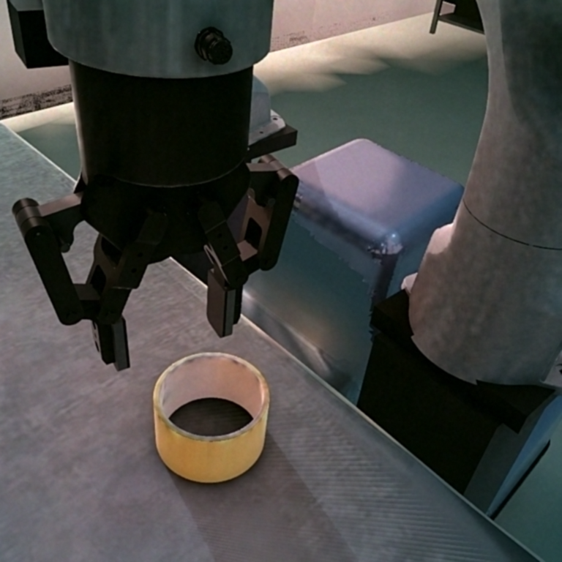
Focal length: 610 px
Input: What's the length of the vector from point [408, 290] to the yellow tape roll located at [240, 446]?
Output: approximately 0.262 m
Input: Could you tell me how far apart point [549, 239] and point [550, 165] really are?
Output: approximately 0.060 m
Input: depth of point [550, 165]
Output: approximately 0.419 m
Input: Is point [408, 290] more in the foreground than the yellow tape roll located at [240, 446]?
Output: nope
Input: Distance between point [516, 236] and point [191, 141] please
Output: approximately 0.307 m
